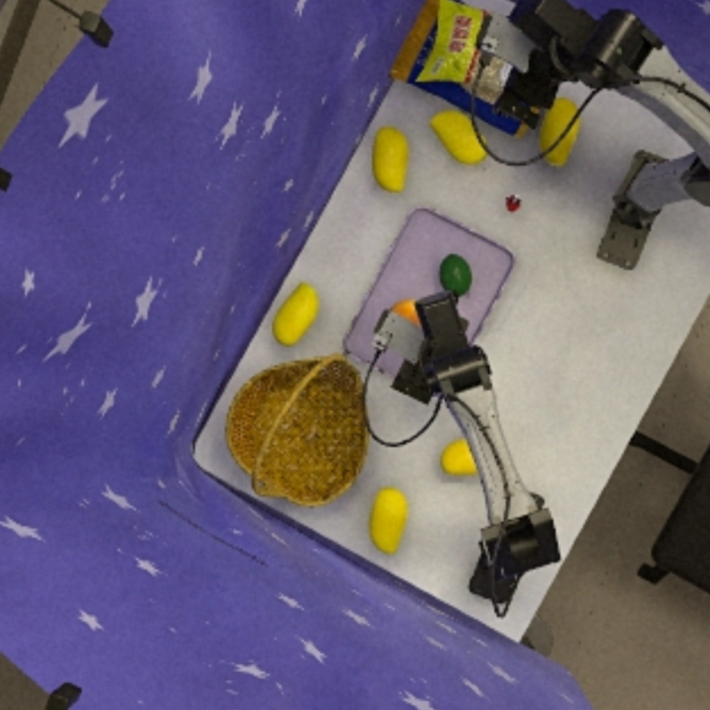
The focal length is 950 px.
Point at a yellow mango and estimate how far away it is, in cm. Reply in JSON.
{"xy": [384, 541], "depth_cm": 162.9}
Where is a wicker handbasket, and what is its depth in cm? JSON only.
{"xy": [259, 436], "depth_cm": 168.3}
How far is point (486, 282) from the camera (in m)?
1.672
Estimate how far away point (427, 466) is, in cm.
167.7
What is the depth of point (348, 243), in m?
1.689
